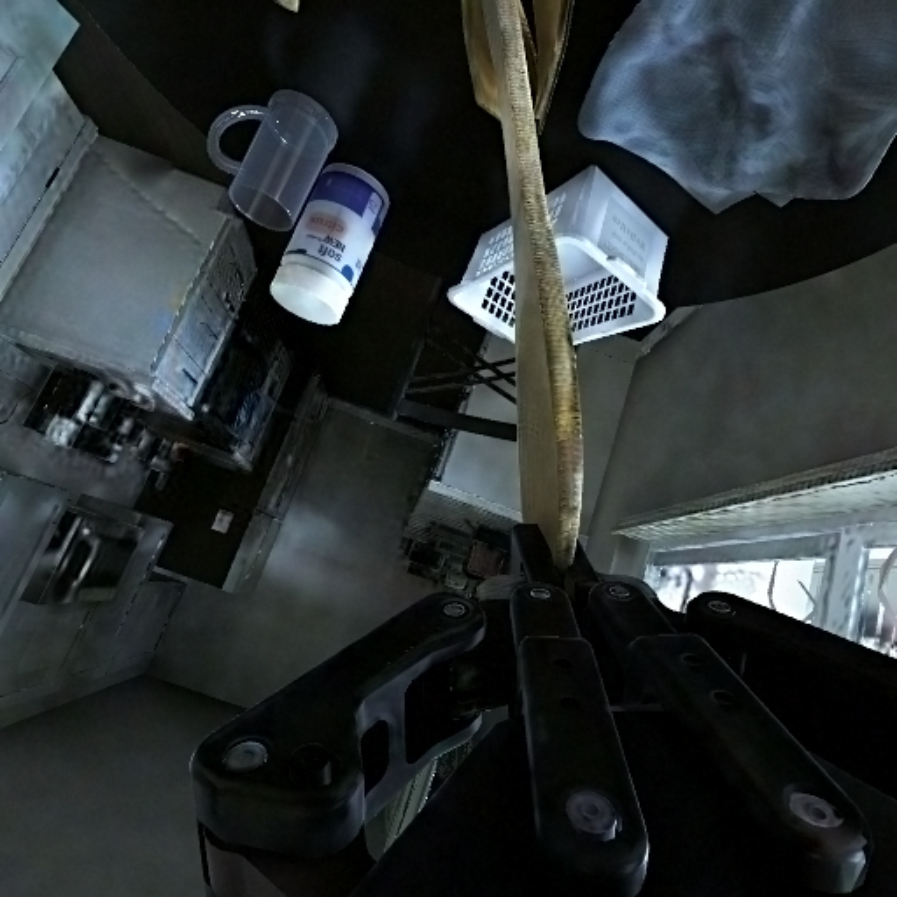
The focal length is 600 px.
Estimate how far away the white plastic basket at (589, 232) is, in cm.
76.0
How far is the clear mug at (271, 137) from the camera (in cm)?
75.3
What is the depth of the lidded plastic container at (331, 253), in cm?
86.2
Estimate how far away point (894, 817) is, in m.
0.075
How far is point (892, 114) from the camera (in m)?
0.518
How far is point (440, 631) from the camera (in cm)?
11.0
